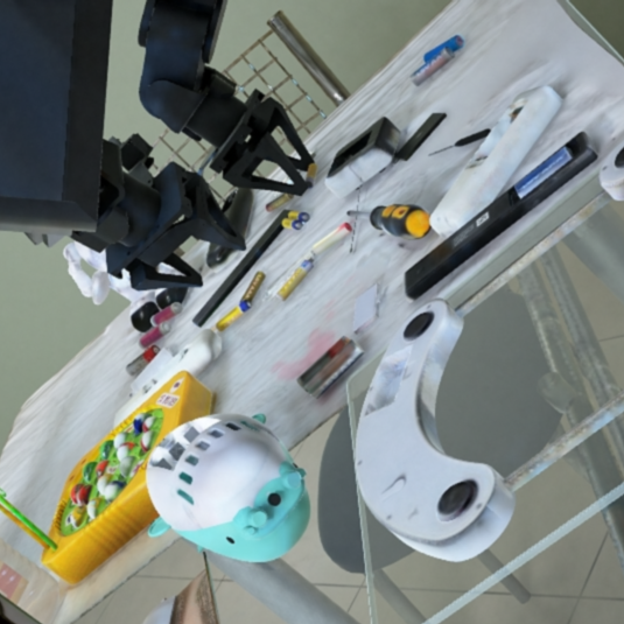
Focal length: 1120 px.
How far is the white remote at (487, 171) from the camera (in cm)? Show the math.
Physical size ≈ 13.9 cm
Endpoints: (441, 236), (549, 86)
Apparent size = sqrt((549 - 441)^2 + (236 - 86)^2) = 185 px
Depth = focal length * physical size / apparent size = 1120 * 13.9 / 185 = 84.2 cm
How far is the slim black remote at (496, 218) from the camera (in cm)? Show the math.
Physical size ≈ 16.3 cm
Endpoints: (403, 293), (592, 142)
Apparent size = sqrt((592 - 403)^2 + (293 - 142)^2) = 242 px
Depth = focal length * physical size / apparent size = 1120 * 16.3 / 242 = 75.4 cm
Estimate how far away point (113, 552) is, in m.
0.931
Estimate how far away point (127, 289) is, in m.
1.359
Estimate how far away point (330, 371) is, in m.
0.815
